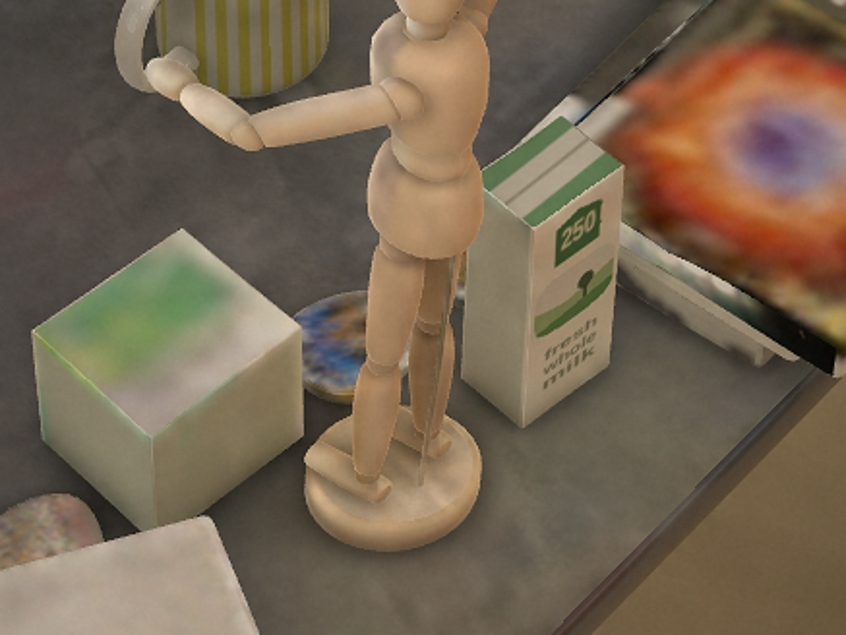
<question>Measure the width of the green white box at 188,405 from the image. I need it in m.</question>
<answer>About 0.11 m, judging by the image.</answer>
<question>dist the green white box at 188,405 to the white green milk carton at 564,227 (m)?</question>
<answer>That's roughly 0.17 m.</answer>
<question>i need the depth for the white green milk carton at 564,227
I need it in m.</question>
<answer>I'd estimate 1.58 m.</answer>
<question>So how far away from us is the wooden figure mannequin at 444,66 in this picture (m)?</question>
<answer>It's 1.42 m away.</answer>
